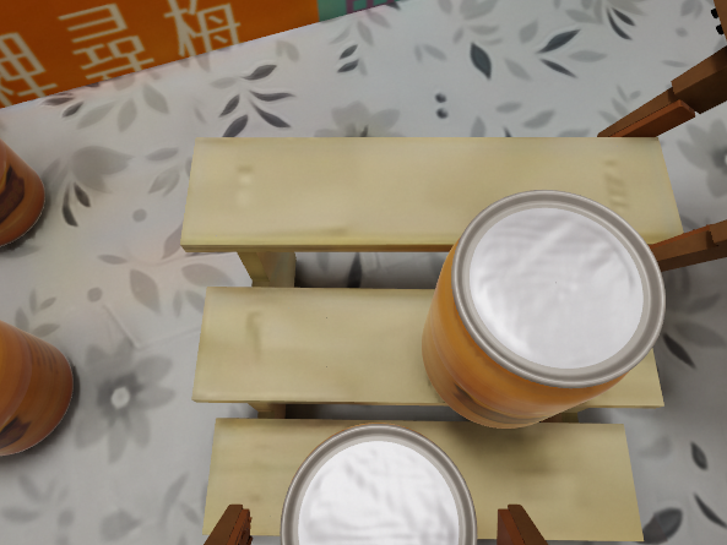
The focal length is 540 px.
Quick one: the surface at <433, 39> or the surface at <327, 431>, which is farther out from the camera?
the surface at <433, 39>

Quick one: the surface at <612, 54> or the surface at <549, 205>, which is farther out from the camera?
the surface at <612, 54>

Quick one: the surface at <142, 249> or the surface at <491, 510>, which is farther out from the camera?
the surface at <142, 249>

